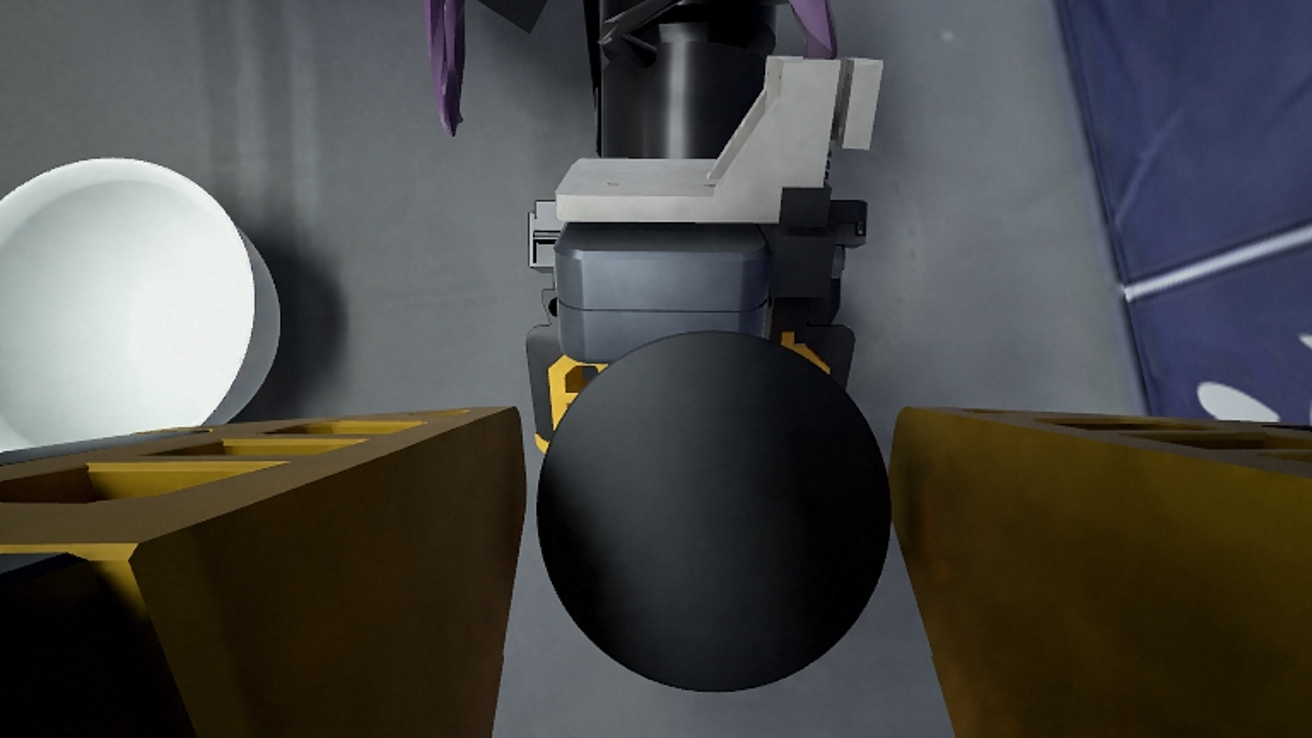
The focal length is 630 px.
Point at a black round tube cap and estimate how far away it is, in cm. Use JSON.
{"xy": [730, 538], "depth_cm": 7.3}
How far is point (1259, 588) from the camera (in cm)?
3.1
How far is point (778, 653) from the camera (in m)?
0.072
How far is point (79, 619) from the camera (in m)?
0.019
